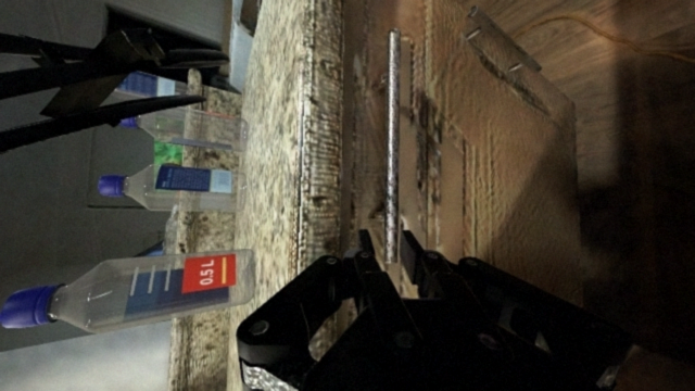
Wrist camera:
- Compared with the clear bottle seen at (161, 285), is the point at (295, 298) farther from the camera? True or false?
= False
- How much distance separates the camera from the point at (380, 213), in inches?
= 7.5
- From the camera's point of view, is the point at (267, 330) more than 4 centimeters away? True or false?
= True
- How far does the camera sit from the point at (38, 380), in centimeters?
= 40.2
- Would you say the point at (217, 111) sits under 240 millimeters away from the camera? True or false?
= False
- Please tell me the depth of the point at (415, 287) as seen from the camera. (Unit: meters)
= 0.233
